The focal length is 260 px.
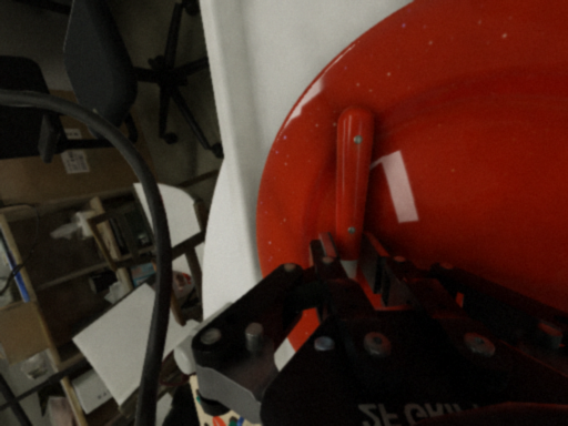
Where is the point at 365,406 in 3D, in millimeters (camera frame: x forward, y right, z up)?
(61, 19, -45)

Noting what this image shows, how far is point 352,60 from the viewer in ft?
0.42

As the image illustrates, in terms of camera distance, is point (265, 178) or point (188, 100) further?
point (188, 100)

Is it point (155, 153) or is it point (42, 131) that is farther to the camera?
point (155, 153)

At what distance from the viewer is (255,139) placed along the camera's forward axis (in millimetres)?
203

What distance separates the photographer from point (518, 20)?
0.09m

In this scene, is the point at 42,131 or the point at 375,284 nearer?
the point at 375,284

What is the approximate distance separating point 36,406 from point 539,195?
6.372 ft

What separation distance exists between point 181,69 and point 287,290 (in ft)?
4.26

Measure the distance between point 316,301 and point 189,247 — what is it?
2.312 ft

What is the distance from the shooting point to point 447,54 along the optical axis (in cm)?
11.0

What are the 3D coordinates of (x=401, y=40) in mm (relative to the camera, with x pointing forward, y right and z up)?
(116, 51, 75)

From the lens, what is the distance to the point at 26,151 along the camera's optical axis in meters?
0.99

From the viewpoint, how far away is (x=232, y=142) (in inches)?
7.55

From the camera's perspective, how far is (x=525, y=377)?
0.224 feet

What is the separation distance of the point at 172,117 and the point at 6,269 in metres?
1.10

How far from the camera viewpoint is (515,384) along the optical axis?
0.07m

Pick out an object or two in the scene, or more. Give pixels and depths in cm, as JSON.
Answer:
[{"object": "office chair", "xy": [92, 48], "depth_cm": 90.4}]
